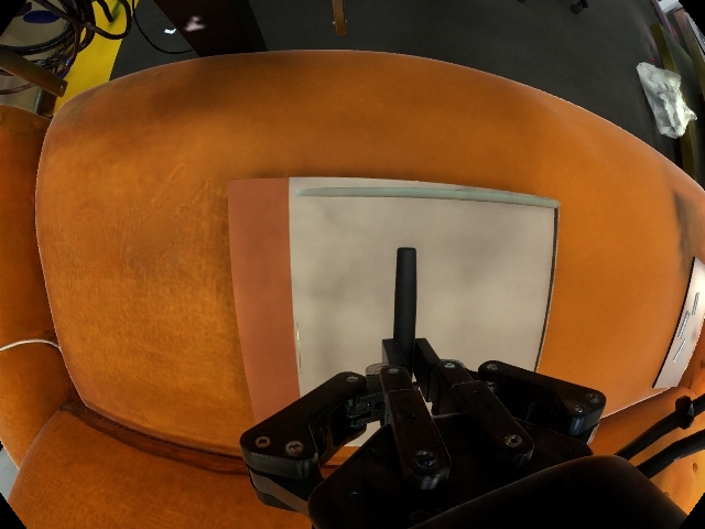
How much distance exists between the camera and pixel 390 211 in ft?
0.709

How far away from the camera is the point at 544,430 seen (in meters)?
0.067

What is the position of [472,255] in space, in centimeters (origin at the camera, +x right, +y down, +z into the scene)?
(9.9, -0.8, 22.5)

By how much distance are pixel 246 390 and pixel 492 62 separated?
3.322 feet

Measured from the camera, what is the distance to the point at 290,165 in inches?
10.13

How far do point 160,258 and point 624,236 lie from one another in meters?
0.603

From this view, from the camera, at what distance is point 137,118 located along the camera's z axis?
0.799 feet

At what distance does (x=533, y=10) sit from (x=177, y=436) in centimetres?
156.5

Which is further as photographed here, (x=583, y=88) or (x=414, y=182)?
(x=583, y=88)

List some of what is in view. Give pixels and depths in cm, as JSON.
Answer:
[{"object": "black marker", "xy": [405, 260], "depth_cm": 14.4}, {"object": "coiled cable", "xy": [120, 36], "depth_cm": 15.4}]

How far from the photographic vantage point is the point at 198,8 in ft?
0.614

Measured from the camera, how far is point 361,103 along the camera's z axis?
256 millimetres

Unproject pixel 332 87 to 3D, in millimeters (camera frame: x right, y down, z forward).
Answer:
(-21, -180, 256)

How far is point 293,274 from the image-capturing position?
0.220 meters

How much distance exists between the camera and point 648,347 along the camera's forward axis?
0.327 m

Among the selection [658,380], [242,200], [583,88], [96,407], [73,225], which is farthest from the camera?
[583,88]

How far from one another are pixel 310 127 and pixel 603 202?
37.6cm

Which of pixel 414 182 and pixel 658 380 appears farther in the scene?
pixel 658 380
